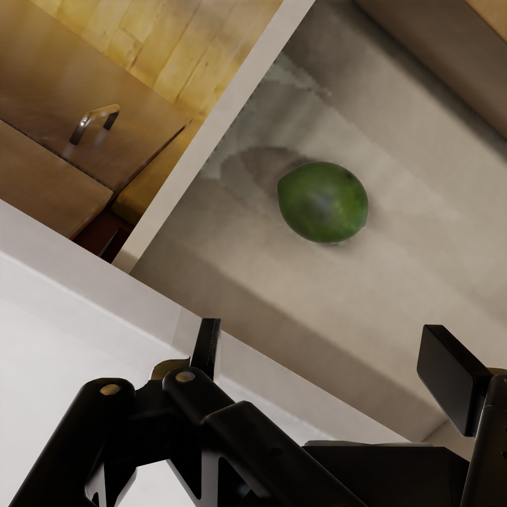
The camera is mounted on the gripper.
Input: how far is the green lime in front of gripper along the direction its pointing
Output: 0.121 m
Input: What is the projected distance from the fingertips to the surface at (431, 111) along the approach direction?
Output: 0.171 m
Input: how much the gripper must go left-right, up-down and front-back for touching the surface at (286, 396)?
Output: left: 0.008 m, then down: 0.056 m, then forward: 0.037 m
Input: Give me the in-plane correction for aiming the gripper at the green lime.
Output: right: 0.030 m, then up: 0.031 m
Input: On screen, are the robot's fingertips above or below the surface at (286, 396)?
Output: above
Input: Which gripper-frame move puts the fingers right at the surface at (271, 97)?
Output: left: 0.011 m, then up: 0.102 m, then forward: 0.169 m
